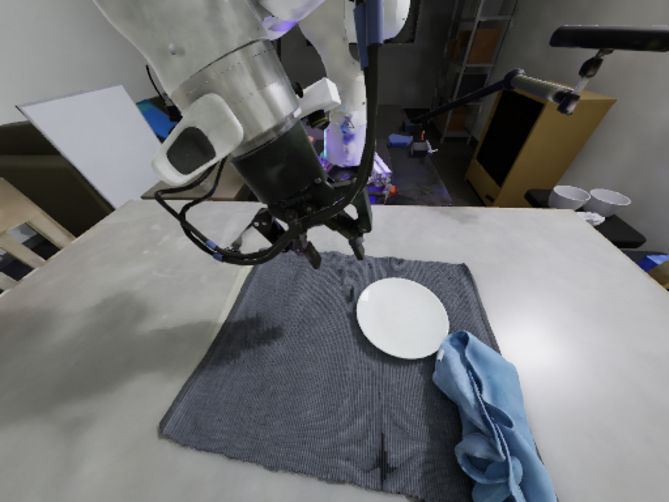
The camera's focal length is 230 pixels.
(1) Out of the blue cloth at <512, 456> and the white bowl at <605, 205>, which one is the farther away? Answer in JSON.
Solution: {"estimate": "white bowl"}
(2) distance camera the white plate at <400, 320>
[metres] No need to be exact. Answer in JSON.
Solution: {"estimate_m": 0.35}
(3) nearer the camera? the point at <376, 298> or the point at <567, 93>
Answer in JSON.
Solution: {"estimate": "point at <376, 298>"}
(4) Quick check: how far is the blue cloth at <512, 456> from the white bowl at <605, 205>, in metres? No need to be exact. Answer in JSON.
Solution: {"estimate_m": 1.42}
